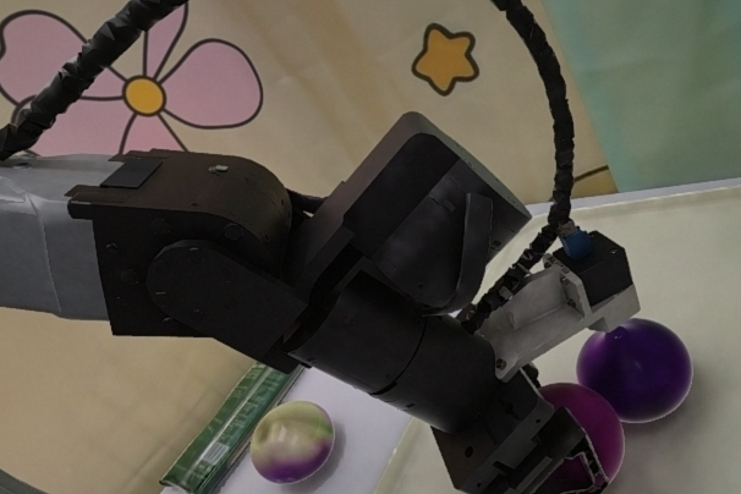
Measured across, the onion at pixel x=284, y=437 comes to 8cm.
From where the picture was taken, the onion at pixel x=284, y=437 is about 46cm away.
